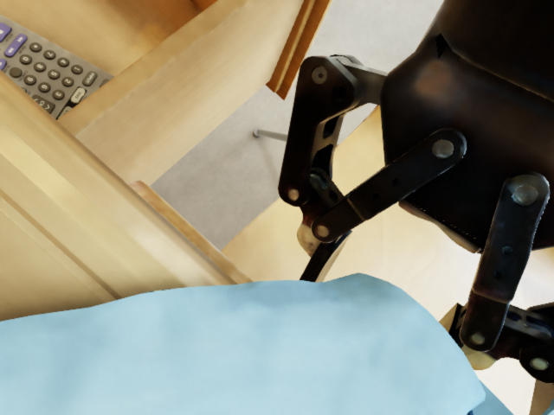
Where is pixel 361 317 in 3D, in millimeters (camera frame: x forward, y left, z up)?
(91, -20, -26)

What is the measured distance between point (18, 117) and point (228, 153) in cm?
80.8

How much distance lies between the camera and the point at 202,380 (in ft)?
0.218

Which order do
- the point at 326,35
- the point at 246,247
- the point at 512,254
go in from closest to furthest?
the point at 512,254
the point at 246,247
the point at 326,35

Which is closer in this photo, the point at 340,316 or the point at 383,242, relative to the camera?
the point at 340,316

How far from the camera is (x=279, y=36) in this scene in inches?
9.17

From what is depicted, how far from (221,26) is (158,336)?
0.134 m

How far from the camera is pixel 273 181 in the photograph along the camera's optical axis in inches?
35.39

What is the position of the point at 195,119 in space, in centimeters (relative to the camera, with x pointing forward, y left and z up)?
(23.0, 4.9, 5.3)

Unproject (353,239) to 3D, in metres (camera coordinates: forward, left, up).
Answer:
(0.482, -0.097, -0.041)

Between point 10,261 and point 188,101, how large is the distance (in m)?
0.136

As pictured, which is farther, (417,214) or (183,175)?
(183,175)

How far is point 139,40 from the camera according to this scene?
0.281 meters

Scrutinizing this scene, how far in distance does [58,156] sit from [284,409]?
74 millimetres

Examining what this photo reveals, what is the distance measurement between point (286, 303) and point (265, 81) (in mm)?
238

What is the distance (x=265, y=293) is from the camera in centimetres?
8.8

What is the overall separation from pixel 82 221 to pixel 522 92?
11.7cm

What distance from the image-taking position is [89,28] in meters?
0.275

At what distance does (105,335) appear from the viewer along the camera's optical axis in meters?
0.067

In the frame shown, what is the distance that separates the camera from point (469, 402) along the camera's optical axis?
0.088 m

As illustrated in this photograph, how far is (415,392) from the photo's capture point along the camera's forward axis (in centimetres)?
8.0

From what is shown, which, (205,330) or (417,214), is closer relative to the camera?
(205,330)

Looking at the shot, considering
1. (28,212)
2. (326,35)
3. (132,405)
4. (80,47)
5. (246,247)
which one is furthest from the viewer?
(326,35)
